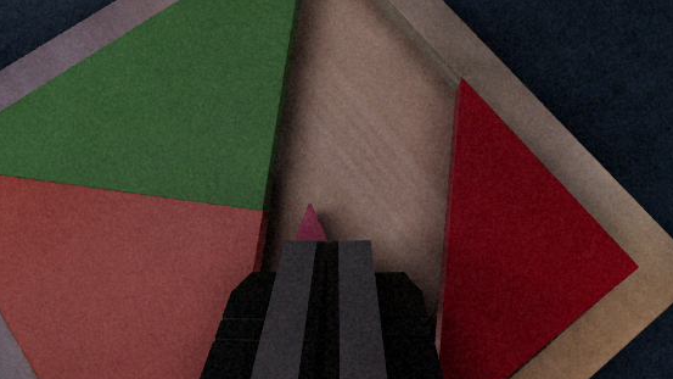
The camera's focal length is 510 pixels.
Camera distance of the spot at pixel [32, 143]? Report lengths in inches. Around 4.0 in.
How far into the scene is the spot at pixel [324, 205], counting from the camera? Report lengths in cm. The camera is 10.4 cm from the spot at pixel [324, 205].
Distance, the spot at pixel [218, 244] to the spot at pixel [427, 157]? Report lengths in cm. Just about 4.6 cm.
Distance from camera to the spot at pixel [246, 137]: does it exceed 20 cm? No.
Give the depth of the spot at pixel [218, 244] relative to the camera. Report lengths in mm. It's 95 mm away.
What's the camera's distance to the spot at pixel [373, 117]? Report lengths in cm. Close to 10.9 cm.
